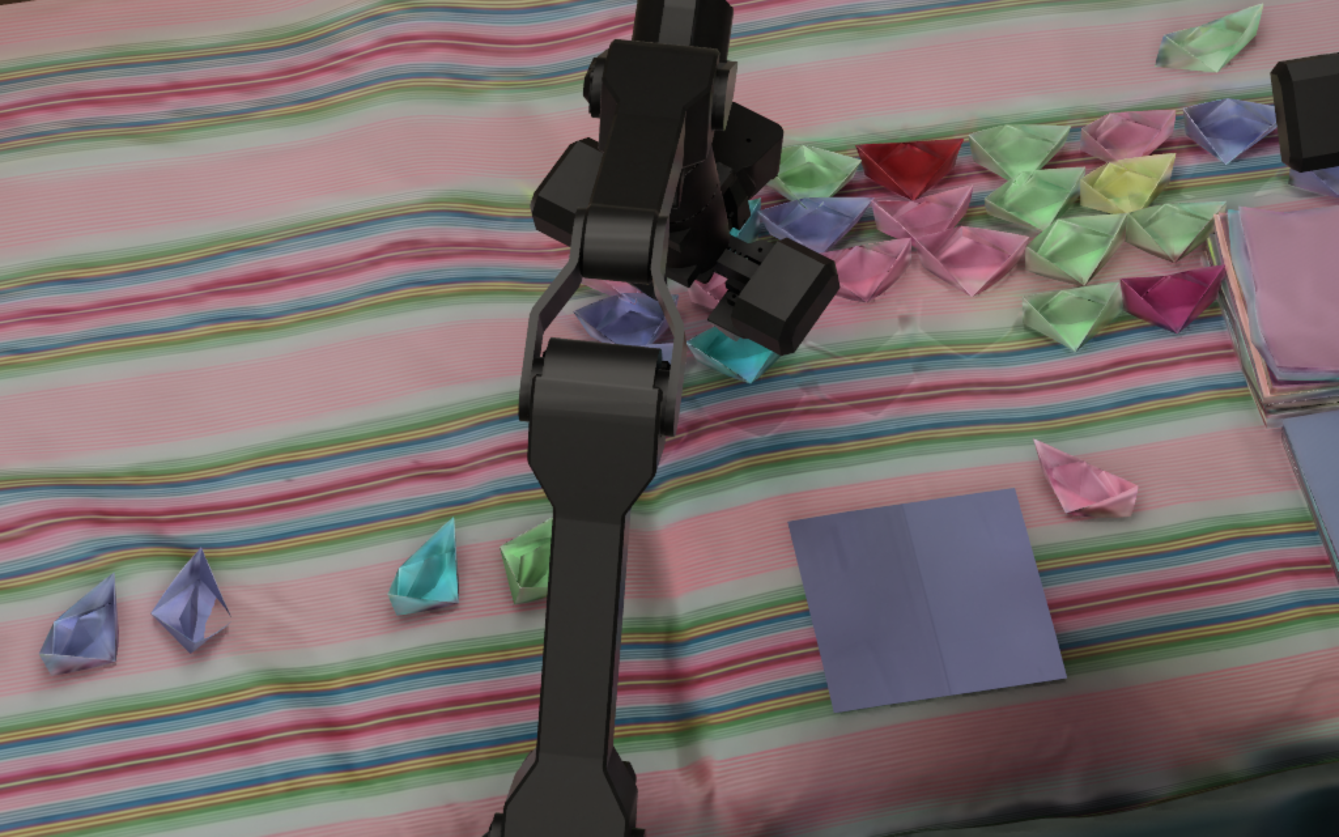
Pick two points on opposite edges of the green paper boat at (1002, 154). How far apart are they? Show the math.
True size ≈ 5.3 cm
Edges: (971, 154), (1055, 154)
Size in the image = 1055 - 971 = 84 px
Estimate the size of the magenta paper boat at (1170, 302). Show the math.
True size ≈ 5.9 cm
Edges: (1123, 309), (1217, 296)
Size in the image = sqrt((1217 - 1123)^2 + (309 - 296)^2) = 95 px
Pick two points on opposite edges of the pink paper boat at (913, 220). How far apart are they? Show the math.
True size ≈ 5.8 cm
Edges: (876, 226), (966, 212)
Size in the image = sqrt((966 - 876)^2 + (226 - 212)^2) = 91 px
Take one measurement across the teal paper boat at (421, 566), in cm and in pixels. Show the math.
True size ≈ 3.6 cm
Edges: (397, 568), (457, 564)
Size in the image = sqrt((457 - 397)^2 + (568 - 564)^2) = 60 px
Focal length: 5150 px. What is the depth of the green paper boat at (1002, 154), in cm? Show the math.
Depth = focal length * true size / size in the image = 5150 * 5.3 / 84 = 324.9 cm
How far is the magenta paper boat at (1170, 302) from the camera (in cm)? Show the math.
Depth = focal length * true size / size in the image = 5150 * 5.9 / 95 = 319.8 cm
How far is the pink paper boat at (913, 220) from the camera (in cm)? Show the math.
Depth = focal length * true size / size in the image = 5150 * 5.8 / 91 = 328.2 cm
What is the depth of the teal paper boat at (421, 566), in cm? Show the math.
Depth = focal length * true size / size in the image = 5150 * 3.6 / 60 = 309.0 cm
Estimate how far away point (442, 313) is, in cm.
320.9
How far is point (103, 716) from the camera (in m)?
3.01
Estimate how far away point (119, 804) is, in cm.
297.7
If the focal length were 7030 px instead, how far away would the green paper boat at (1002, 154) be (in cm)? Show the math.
Depth = focal length * true size / size in the image = 7030 * 5.3 / 84 = 443.6 cm
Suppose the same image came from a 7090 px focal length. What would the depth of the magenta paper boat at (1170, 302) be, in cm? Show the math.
Depth = focal length * true size / size in the image = 7090 * 5.9 / 95 = 440.3 cm
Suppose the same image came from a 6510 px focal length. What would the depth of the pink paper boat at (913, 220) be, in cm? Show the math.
Depth = focal length * true size / size in the image = 6510 * 5.8 / 91 = 414.9 cm
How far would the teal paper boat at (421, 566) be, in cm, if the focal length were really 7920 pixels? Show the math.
Depth = focal length * true size / size in the image = 7920 * 3.6 / 60 = 475.2 cm
